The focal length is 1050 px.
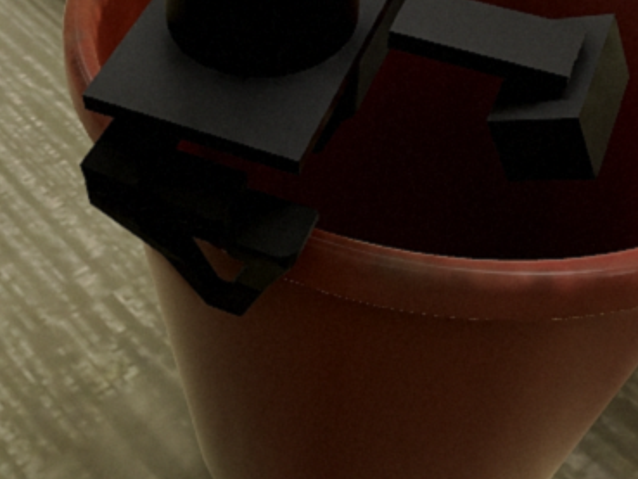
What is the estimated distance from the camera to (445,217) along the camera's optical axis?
656mm

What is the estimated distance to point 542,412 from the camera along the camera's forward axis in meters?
0.427

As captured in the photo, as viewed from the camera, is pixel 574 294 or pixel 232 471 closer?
pixel 574 294

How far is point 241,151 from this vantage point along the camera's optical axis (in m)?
0.281

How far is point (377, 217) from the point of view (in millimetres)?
667

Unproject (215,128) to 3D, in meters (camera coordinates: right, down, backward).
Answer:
(-0.028, -0.030, -0.282)

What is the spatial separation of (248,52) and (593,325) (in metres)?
0.167

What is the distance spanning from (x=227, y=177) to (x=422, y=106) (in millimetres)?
334

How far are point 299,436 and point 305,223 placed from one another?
0.176 metres

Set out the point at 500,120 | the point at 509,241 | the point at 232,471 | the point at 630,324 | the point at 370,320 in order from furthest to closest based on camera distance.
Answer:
1. the point at 509,241
2. the point at 232,471
3. the point at 630,324
4. the point at 370,320
5. the point at 500,120

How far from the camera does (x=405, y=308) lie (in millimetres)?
335

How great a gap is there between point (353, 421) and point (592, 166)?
0.591 feet

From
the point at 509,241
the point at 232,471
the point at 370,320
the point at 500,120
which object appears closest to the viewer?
the point at 500,120

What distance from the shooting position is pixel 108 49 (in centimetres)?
44.4

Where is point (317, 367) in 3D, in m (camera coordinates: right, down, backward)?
(-0.001, 0.048, -0.401)

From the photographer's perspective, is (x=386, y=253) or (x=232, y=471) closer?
(x=386, y=253)

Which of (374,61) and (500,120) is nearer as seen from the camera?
(500,120)

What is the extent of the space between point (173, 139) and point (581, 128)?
0.115 metres

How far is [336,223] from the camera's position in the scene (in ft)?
2.188

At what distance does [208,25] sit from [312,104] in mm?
35

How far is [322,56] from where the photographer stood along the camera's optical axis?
0.971ft

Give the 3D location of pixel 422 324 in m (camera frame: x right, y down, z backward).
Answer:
(0.035, 0.029, -0.362)

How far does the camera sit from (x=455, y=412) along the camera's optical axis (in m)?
0.412
